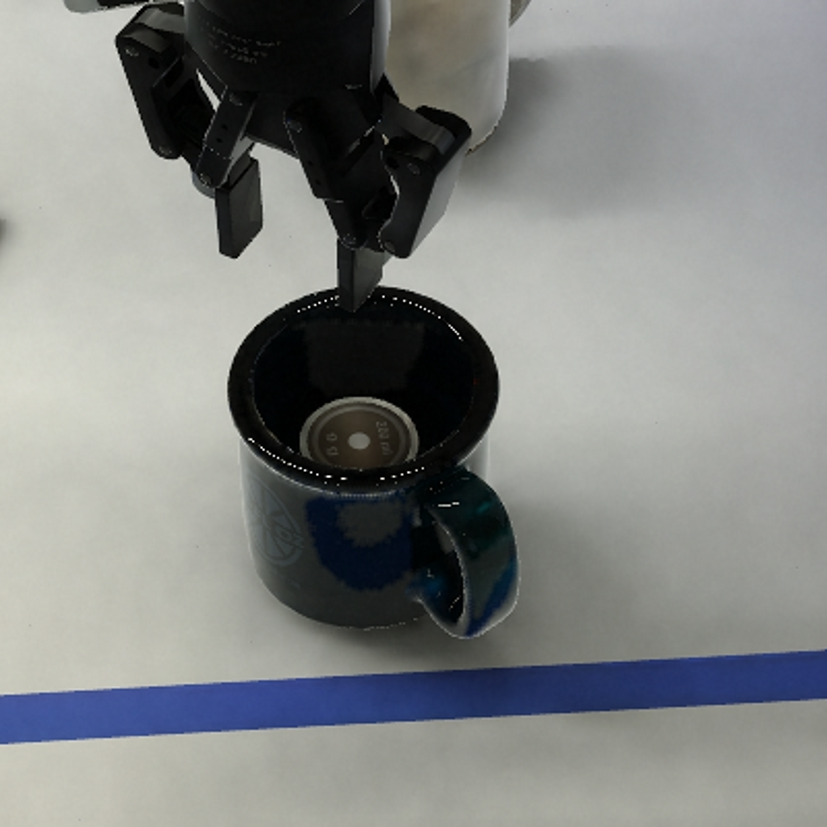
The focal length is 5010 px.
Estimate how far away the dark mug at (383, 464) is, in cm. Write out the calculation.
Real size: about 9.7 cm
Edges: (239, 480), (489, 453)
Size in pixels = sqrt((489 - 239)^2 + (480 - 453)^2) = 251 px
Depth = focal length * real size / size in pixels = 5010 * 9.7 / 251 = 193.6 cm
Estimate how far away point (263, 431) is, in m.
1.907
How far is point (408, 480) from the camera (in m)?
1.890
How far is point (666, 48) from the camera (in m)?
2.165
